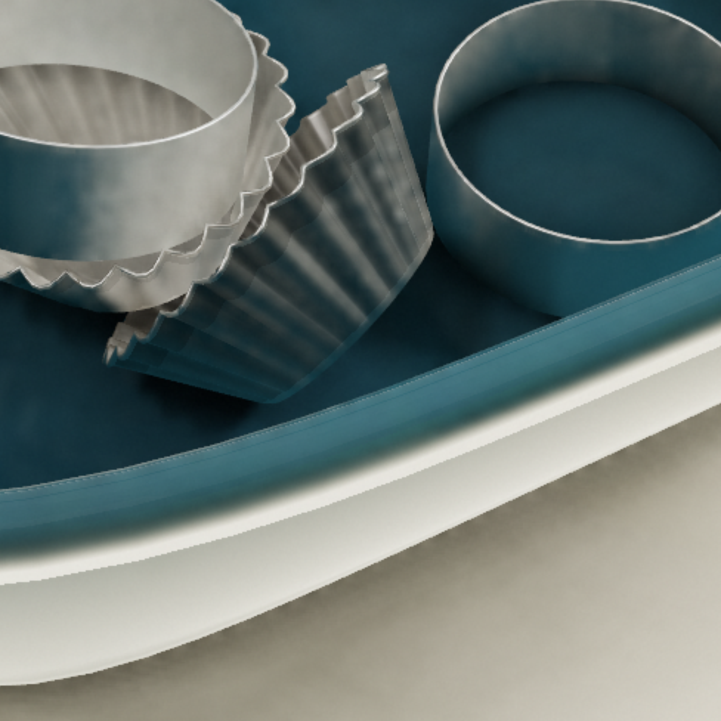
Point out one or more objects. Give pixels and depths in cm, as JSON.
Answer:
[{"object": "pastry ring", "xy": [34, 219], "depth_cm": 22.9}]

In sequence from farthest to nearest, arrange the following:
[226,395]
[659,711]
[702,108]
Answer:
1. [702,108]
2. [226,395]
3. [659,711]

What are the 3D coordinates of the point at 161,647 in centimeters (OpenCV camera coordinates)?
(-2.4, 3.5, 22.5)

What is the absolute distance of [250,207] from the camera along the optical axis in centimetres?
24.7

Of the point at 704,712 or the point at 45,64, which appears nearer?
the point at 704,712

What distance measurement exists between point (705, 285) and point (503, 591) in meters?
0.092

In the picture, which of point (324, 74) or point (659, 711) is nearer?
point (659, 711)

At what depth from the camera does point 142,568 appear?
0.548 feet

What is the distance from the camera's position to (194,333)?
228 mm

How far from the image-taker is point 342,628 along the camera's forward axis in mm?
239

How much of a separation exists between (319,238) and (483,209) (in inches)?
1.51

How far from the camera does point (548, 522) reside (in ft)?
0.816

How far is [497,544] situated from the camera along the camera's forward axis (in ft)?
0.809

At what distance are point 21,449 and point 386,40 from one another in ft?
0.304

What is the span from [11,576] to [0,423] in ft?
0.348

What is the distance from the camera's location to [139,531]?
0.147 metres

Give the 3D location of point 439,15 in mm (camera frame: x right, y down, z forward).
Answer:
(13, -55, 299)

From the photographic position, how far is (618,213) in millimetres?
276
